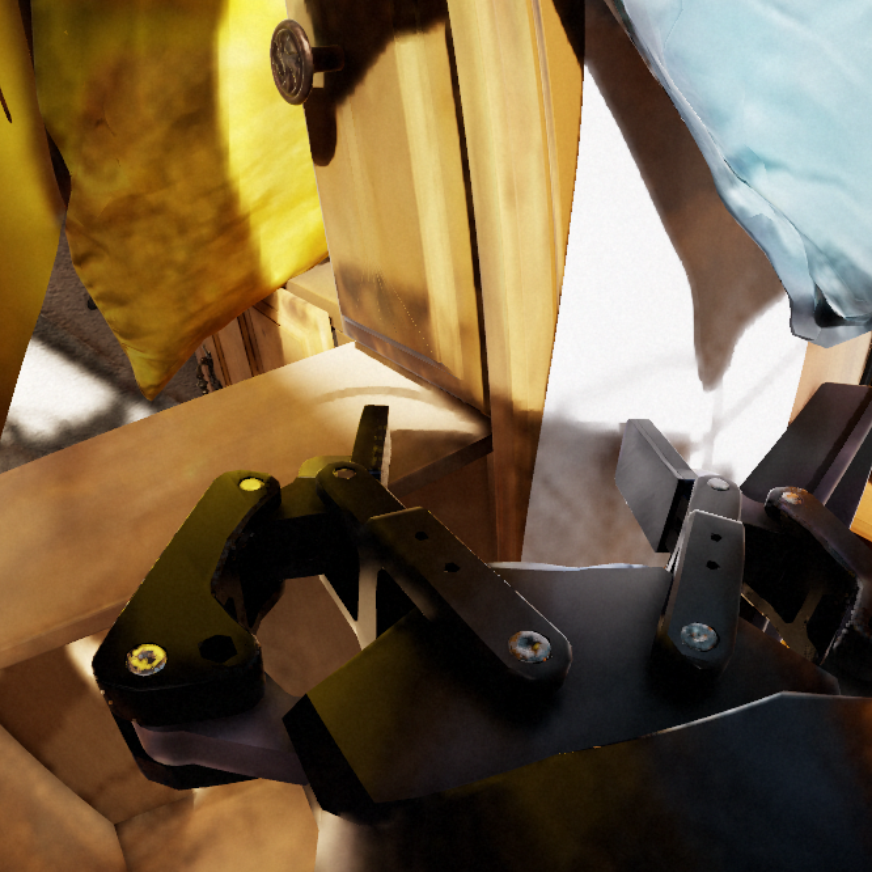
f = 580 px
Question: Ignoring left-right and up-down, how far ahead of the fingers along the gripper's pointing direction is pixel x=26, y=98?
Answer: 16.4 centimetres.

Question: I'd like the distance from the camera to pixel x=436, y=460.
Answer: 21.4 centimetres.

Question: From the camera's perspective on the wrist, up or down to point at pixel x=26, y=98?
Answer: Up.

Question: What's the forward offset of pixel x=411, y=362 from the fingertips along the tool axis?
Answer: 6.9 centimetres.

Question: Sighting down the gripper, is pixel x=436, y=460 within 5 centimetres of that line? (yes/no)
Answer: Yes.

Question: Would the tool's pointing direction hit within 4 centimetres of pixel x=411, y=362? (yes/no)
Answer: Yes.

